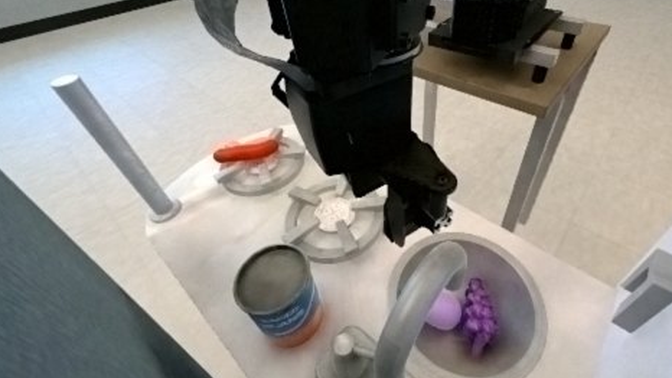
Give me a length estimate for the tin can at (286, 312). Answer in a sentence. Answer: The true length of the tin can at (286, 312), not its pixel size, is 10.1 centimetres.
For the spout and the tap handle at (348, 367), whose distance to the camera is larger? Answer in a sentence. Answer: Between the spout and the tap handle at (348, 367), the one lying at greater depth is the tap handle.
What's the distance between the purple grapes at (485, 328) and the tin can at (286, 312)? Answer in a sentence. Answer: A string stretched from the purple grapes at (485, 328) to the tin can at (286, 312) would measure 20.5 centimetres.
